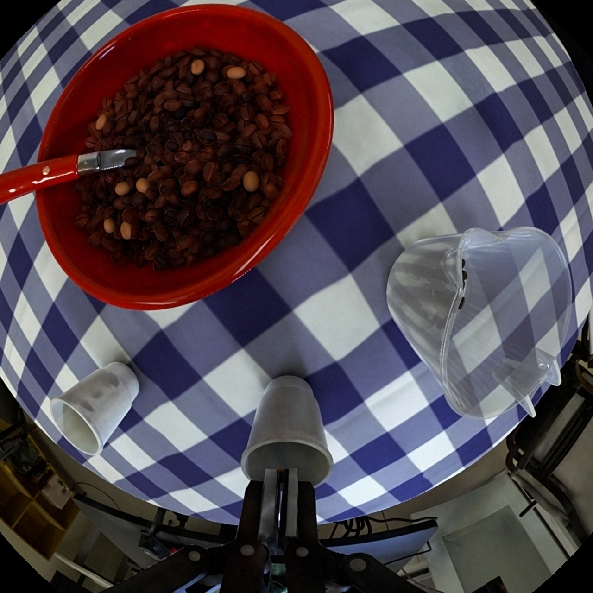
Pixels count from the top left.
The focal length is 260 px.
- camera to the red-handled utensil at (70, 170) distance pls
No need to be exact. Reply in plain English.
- I'd say 9 centimeters.
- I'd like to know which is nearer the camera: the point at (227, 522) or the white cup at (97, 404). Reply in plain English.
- The white cup at (97, 404).
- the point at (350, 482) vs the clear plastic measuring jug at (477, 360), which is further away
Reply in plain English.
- My answer is the point at (350, 482).
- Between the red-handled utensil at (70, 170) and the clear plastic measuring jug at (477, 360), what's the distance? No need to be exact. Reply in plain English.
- About 25 centimeters apart.
